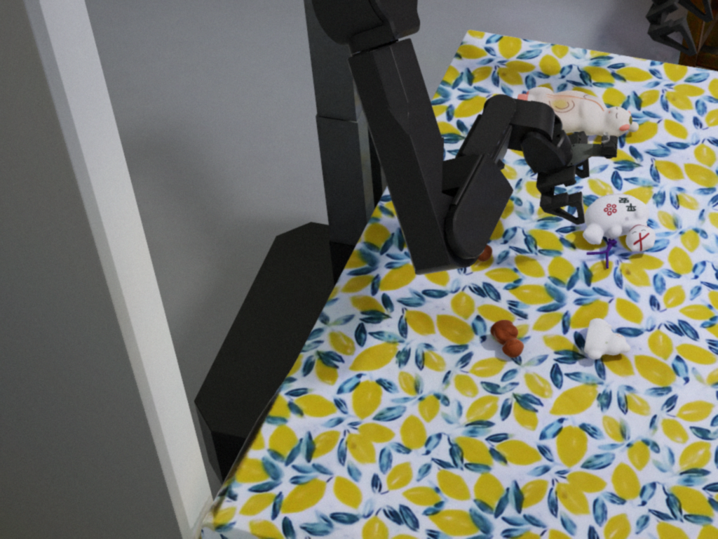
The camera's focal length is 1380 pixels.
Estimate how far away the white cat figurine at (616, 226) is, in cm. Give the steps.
Actual span ≈ 11.7 cm
Opposite edges: (586, 241), (649, 211)
Span in pixels = √((649 - 586)² + (241 - 211)²) = 70 px
Depth = focal length · actual span / span in pixels = 1380 · 11.7 / 70 = 230.7 cm
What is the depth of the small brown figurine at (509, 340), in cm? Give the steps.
Actual span ≈ 6.4 cm
Opposite edges: (497, 321), (519, 355)
Span in pixels = √((519 - 497)² + (355 - 321)²) = 40 px
Depth = focal length · actual span / span in pixels = 1380 · 6.4 / 40 = 220.8 cm
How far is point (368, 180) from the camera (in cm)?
245.2
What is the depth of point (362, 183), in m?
2.424
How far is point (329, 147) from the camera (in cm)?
238.5
